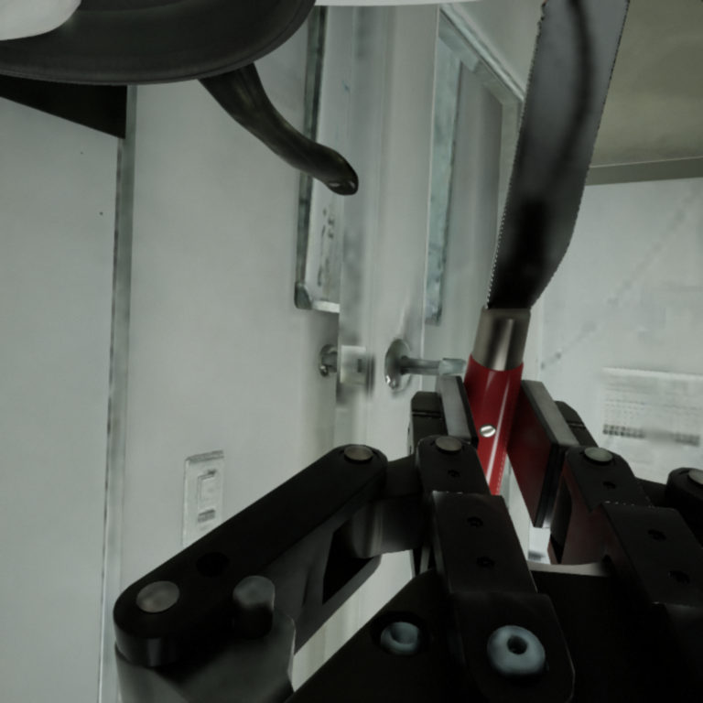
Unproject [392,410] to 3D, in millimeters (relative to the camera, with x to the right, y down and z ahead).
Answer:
(66, 95, 1006)

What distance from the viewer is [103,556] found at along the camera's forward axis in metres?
0.72

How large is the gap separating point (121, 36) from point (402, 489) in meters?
0.38

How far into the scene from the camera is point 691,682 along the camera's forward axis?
0.07 m

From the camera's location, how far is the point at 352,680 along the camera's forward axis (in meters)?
0.08

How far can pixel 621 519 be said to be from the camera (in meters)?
0.10

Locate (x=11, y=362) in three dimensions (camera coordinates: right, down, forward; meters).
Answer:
(-0.333, 0.011, 0.613)

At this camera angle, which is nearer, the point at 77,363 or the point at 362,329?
the point at 77,363

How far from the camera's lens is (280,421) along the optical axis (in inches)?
39.48

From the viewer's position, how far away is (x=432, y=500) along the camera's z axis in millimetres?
101

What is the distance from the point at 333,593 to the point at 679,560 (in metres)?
0.06

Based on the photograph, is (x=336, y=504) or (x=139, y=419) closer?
(x=336, y=504)

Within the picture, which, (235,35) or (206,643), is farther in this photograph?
(235,35)

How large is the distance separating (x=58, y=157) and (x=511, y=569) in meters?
0.68

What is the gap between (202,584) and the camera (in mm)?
87

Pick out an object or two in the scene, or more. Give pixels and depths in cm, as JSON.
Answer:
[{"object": "knife", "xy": [565, 61], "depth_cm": 12.1}]

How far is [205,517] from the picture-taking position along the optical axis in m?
0.85

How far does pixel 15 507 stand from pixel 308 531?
631 millimetres
